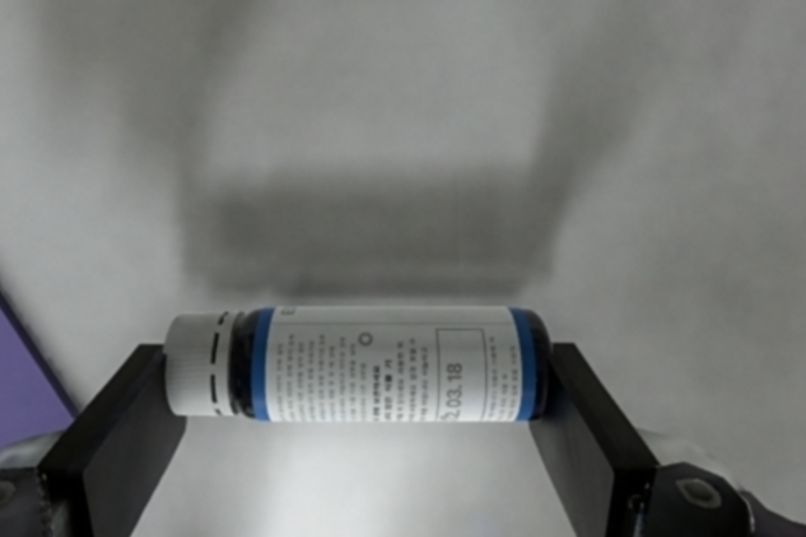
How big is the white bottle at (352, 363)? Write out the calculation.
Real size ≈ 6.2 cm
Opposite edges: (230, 363), (546, 363)
Size in pixels = 546 − 230 = 316 px
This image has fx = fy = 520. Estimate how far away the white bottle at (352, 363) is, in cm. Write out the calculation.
Depth = focal length × real size / size in pixels = 520 × 6.2 / 316 = 10.2 cm
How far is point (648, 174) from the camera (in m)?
0.12
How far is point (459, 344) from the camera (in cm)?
10.3
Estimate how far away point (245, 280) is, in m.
0.13
